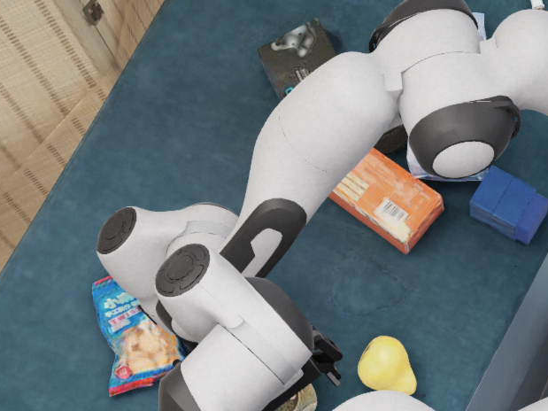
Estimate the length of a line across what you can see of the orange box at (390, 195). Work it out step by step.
True size ≈ 9.7 cm
Opposite edges: (368, 226), (408, 172)
Size in pixels = √((408 - 368)² + (226 - 172)²) = 67 px
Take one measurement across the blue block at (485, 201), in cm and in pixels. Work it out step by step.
True size ≈ 8.3 cm
Opposite edges: (478, 220), (500, 169)
Size in pixels = √((500 - 478)² + (220 - 169)²) = 56 px
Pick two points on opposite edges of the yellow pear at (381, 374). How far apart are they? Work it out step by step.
True size ≈ 6.9 cm
Opposite edges: (363, 383), (409, 363)
Size in pixels = √((409 - 363)² + (383 - 363)²) = 50 px
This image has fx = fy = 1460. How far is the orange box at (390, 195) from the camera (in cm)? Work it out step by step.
Depth = focal length · true size / size in pixels = 1460 · 9.7 / 67 = 211.4 cm
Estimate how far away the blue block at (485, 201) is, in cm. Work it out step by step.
Depth = focal length · true size / size in pixels = 1460 · 8.3 / 56 = 216.4 cm
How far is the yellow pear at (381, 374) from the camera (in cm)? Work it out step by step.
Depth = focal length · true size / size in pixels = 1460 · 6.9 / 50 = 201.5 cm
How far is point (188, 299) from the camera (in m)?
1.513
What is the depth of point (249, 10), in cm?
222.5
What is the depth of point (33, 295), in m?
2.143
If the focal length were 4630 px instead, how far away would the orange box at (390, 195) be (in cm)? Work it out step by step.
Depth = focal length · true size / size in pixels = 4630 · 9.7 / 67 = 670.3 cm
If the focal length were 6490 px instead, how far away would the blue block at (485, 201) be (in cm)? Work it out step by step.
Depth = focal length · true size / size in pixels = 6490 · 8.3 / 56 = 961.9 cm
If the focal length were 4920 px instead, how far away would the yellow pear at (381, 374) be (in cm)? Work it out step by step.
Depth = focal length · true size / size in pixels = 4920 · 6.9 / 50 = 679.0 cm
